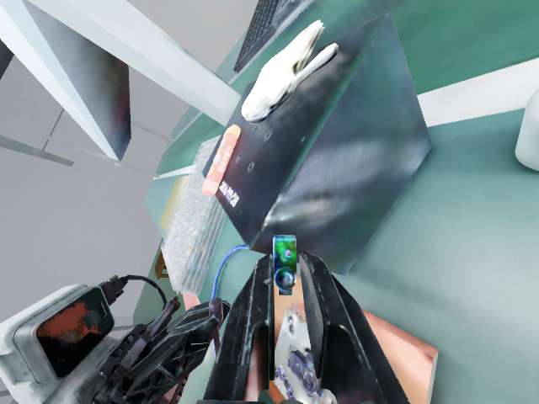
Please report the left/right offset of the red candy pack @ x=212, y=186 from the gripper. Use a full sentence.
Answer:
The TCP must translate sideways to align with the red candy pack @ x=212, y=186, by 68 millimeters to the left.
How far ahead along the tool axis is the red candy pack @ x=212, y=186 from the TCP? Use a full sentence.
Answer:
The axial distance from the jaws to the red candy pack @ x=212, y=186 is 80 millimeters.
